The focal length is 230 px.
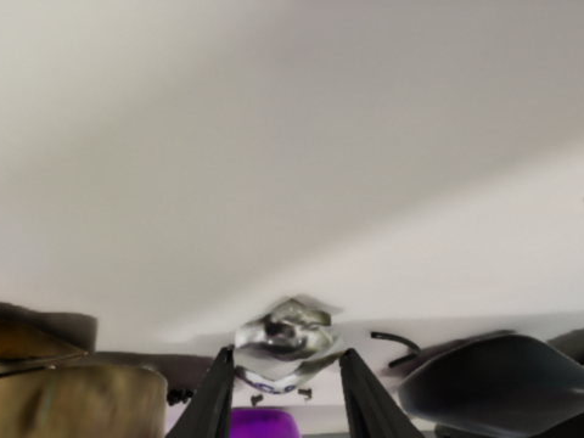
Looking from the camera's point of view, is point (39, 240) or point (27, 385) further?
point (27, 385)

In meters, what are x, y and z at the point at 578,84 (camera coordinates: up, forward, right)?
(0.023, 0.044, 0.049)

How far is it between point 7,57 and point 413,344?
15.3cm

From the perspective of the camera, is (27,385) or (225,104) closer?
(225,104)

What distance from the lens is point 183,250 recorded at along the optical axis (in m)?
0.058

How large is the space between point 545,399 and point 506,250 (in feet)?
0.261

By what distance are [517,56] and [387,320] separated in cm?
9.2

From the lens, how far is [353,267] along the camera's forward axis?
73 millimetres

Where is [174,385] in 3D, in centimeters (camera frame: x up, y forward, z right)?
(-9.7, 13.0, -7.1)

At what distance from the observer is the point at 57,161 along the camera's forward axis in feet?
0.128

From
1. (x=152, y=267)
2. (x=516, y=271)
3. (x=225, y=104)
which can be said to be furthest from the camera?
(x=516, y=271)

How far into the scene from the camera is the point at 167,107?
3.6cm

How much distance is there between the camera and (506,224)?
2.67 inches

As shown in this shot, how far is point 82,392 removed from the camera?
8.0 cm

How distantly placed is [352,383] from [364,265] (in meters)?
0.051

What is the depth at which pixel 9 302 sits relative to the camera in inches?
2.46

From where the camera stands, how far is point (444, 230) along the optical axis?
66 millimetres
